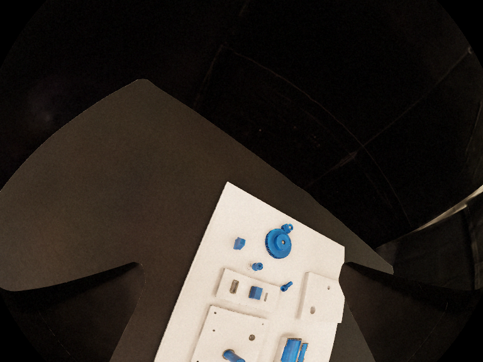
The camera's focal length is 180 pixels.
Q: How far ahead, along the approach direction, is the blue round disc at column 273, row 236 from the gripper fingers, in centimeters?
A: approx. 26.9 cm
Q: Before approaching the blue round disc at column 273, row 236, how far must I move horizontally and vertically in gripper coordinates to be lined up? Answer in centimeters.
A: right 6.3 cm and down 9.5 cm
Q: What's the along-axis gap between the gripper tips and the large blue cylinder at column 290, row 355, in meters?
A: approx. 0.115 m
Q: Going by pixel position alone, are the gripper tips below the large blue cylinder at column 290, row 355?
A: no
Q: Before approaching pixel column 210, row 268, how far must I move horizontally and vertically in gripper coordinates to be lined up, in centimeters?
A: left 5.0 cm and down 11.9 cm
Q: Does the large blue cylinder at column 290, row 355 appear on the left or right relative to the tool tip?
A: right
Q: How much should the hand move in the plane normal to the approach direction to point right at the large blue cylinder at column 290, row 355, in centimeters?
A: right 8.5 cm and down 27.8 cm
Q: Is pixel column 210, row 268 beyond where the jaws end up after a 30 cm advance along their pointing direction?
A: no
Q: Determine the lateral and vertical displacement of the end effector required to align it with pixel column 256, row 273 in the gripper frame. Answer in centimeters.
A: right 2.7 cm and down 14.7 cm
